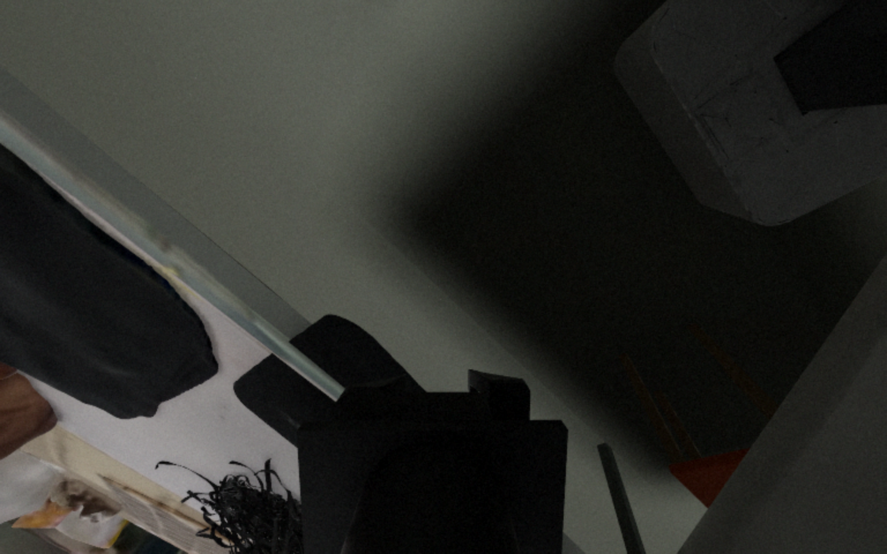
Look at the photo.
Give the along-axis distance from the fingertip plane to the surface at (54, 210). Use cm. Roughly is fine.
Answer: Around 7 cm forward.
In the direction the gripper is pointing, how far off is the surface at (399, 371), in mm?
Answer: It's 68 mm.
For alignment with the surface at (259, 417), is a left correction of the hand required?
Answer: yes
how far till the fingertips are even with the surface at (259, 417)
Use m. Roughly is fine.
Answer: 0.18 m along the approach axis.
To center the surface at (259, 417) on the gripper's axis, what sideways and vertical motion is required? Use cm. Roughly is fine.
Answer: In the tool frame, pointing the fingers straight at the surface at (259, 417) calls for a shift of 28 cm to the left and 15 cm down.
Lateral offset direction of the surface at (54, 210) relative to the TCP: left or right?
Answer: Looks like left.
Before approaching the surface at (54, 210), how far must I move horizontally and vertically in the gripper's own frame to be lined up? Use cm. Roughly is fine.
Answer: You'd move 38 cm to the left and 14 cm up.
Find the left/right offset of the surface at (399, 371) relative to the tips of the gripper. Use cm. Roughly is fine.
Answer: About 4 cm to the left, I think.
